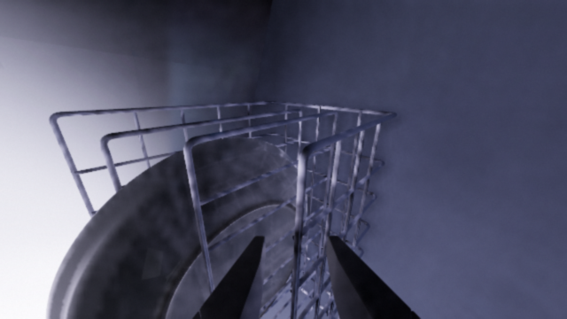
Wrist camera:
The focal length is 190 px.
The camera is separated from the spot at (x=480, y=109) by 9.7 centimetres.
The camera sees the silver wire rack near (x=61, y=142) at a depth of 10.3 centimetres.
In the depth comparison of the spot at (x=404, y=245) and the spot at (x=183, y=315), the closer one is the spot at (x=183, y=315).
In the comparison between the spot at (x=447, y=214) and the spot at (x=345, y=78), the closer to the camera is the spot at (x=447, y=214).
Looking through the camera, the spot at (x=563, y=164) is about 8.4 centimetres away.
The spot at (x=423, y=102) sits 11.3 centimetres from the camera.
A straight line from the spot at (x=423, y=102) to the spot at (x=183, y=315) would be 18.0 centimetres long.
